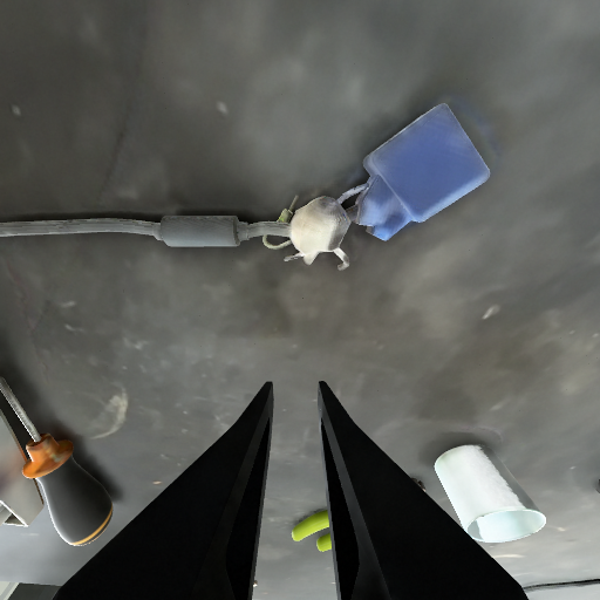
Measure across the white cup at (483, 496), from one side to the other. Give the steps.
Actual span ≈ 5.0 cm
Edges: (458, 517), (512, 475)
Span in pixels = √((512 − 458)² + (517 − 475)²) = 68 px
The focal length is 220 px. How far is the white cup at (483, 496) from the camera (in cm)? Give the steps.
Distance = focal length × actual span ÷ span in pixels = 220 × 5.0 ÷ 68 = 16.2 cm
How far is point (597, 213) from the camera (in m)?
0.103
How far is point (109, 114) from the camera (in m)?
0.084
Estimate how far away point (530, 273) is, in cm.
11.5
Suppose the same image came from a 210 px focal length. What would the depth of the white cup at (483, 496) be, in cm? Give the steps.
Distance = focal length × actual span ÷ span in pixels = 210 × 5.0 ÷ 68 = 15.4 cm
